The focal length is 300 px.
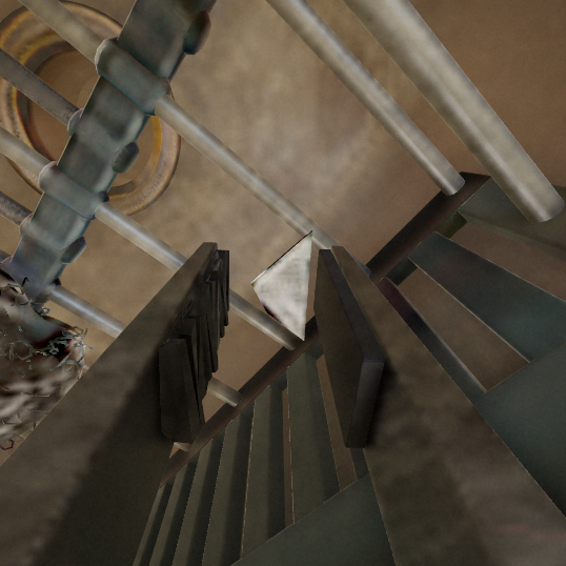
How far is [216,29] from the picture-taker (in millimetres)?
161

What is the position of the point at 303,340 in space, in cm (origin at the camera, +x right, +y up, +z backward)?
(0.7, -2.1, -10.9)

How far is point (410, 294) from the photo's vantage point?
11.5 centimetres

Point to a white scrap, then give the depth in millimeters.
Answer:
(284, 302), 102 millimeters

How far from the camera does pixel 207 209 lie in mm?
199

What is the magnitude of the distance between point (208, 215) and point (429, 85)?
16.7cm

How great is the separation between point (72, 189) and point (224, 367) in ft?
0.509

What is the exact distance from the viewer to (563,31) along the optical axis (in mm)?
98

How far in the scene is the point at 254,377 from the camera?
125mm

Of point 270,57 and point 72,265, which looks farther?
point 72,265

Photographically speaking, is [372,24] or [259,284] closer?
[372,24]

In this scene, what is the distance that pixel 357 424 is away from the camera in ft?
0.152

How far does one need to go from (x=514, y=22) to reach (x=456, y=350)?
0.120 m

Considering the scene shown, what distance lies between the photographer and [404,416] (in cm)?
3.5

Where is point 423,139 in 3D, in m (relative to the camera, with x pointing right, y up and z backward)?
(0.038, 0.039, -0.084)

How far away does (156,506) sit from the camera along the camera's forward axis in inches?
4.87

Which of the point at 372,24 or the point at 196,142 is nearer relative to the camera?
the point at 372,24
